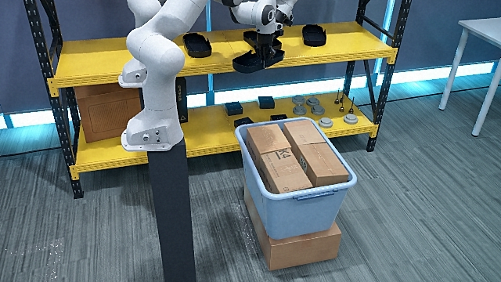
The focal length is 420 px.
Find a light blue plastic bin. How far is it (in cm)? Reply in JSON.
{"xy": [314, 206], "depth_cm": 190.7}
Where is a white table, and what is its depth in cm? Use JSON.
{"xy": [487, 31], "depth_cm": 289.4}
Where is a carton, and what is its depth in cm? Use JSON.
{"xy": [271, 248], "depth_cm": 200.1}
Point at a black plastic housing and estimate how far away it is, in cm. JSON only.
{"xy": [240, 64], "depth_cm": 208.1}
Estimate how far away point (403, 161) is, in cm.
286.8
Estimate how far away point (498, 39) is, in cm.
277.4
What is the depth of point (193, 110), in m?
2.911
